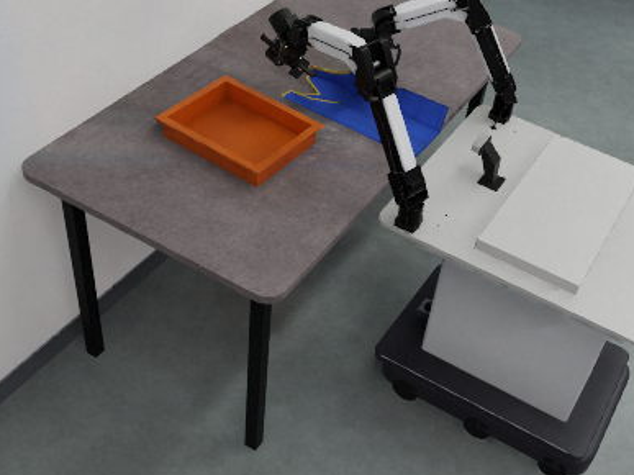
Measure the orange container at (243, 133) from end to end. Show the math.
Actual size ≈ 34.8 cm
Edges: (185, 98), (294, 158)
Size in pixels = sqrt((294 - 185)^2 + (158 - 98)^2) = 124 px
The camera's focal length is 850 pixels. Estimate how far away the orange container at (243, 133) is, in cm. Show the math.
Depth = focal length * actual size / size in pixels = 850 * 34.8 / 124 = 238.5 cm
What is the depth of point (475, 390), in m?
2.568
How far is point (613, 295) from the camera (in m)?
2.073
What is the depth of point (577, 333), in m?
2.289
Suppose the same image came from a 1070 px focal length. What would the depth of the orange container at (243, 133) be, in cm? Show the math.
Depth = focal length * actual size / size in pixels = 1070 * 34.8 / 124 = 300.3 cm
